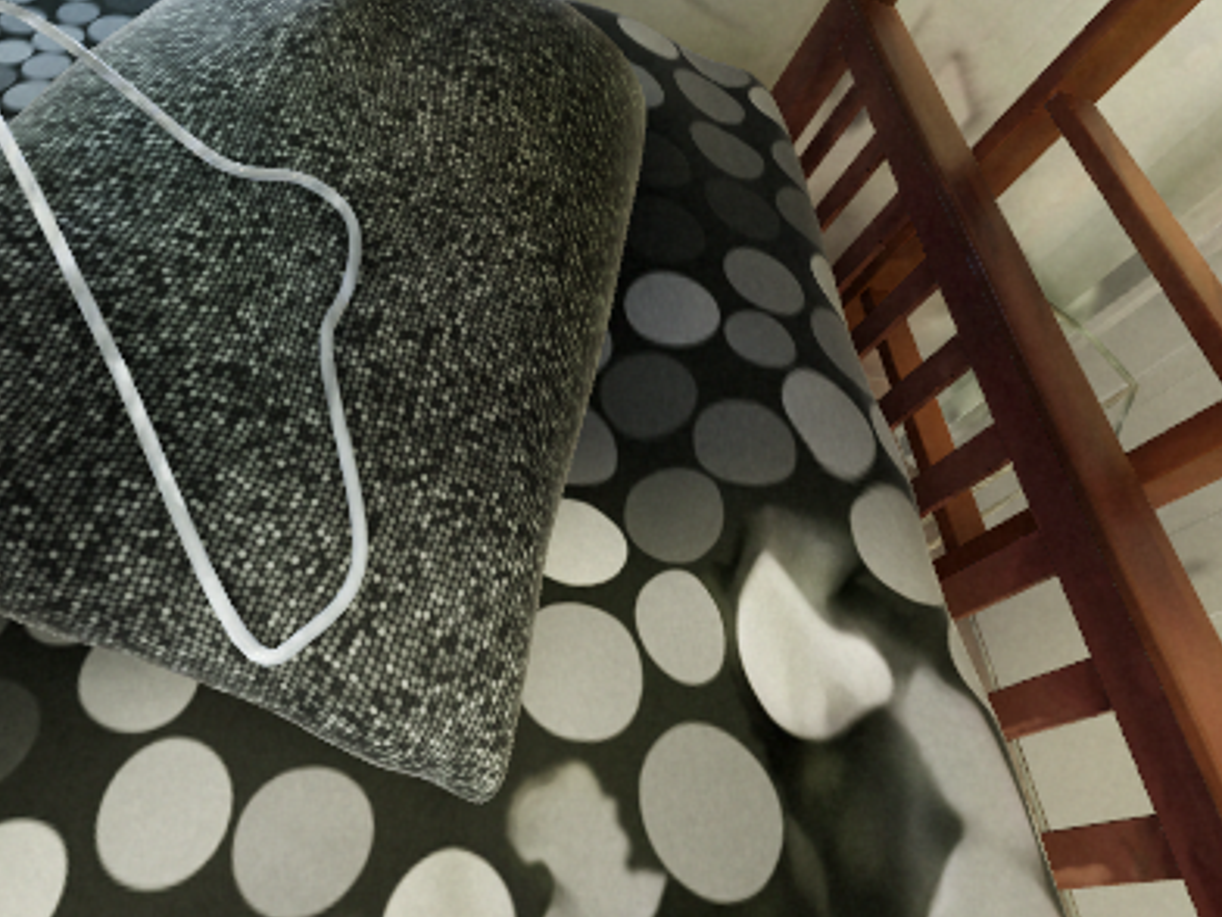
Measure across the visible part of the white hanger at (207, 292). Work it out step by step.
Actual size ≈ 15.2 cm
Endpoints: (97, 345), (357, 221)
Apparent size = √((357 − 97)² + (345 − 221)²) = 288 px
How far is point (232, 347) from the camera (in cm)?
41.7
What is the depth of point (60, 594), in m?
0.379
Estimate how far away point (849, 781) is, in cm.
49.3
